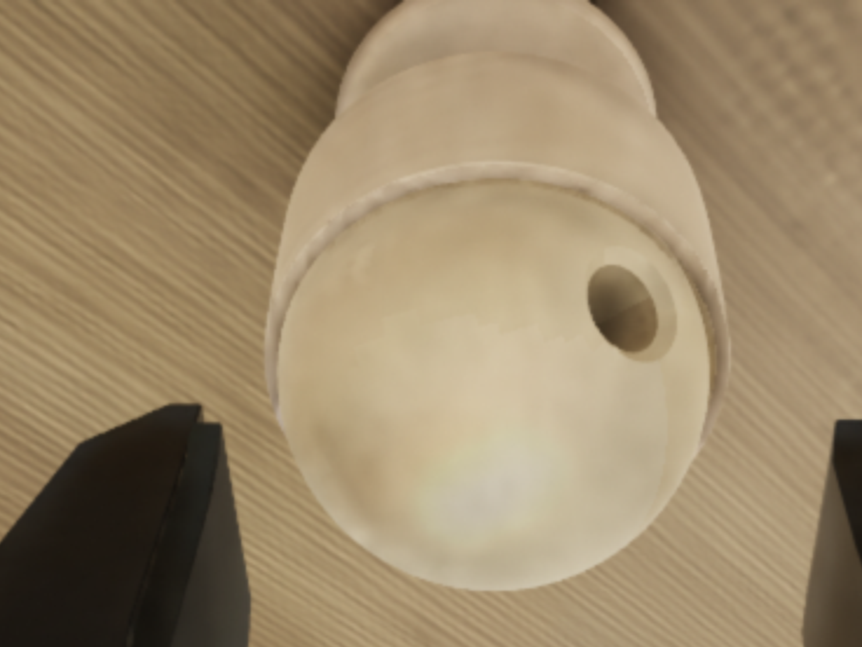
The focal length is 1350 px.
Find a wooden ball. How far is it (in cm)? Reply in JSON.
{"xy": [518, 315], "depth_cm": 11.5}
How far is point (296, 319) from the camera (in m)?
0.125
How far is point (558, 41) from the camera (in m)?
0.166
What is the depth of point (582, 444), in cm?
11.7
